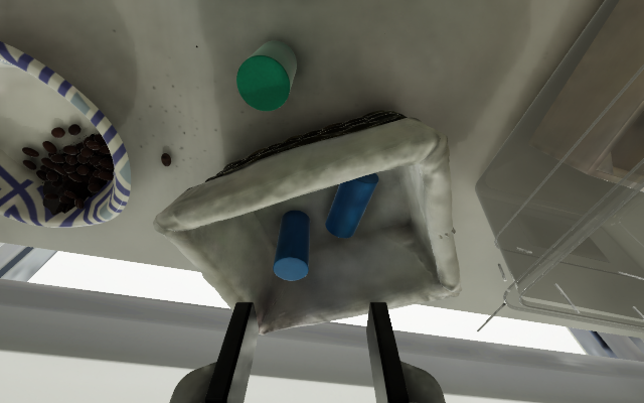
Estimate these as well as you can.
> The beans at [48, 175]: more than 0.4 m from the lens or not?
no
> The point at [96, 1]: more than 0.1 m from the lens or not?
yes
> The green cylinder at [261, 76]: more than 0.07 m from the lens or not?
yes
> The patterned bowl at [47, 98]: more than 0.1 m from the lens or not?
yes
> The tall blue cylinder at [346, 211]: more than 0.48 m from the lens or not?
no
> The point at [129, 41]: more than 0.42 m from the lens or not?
no
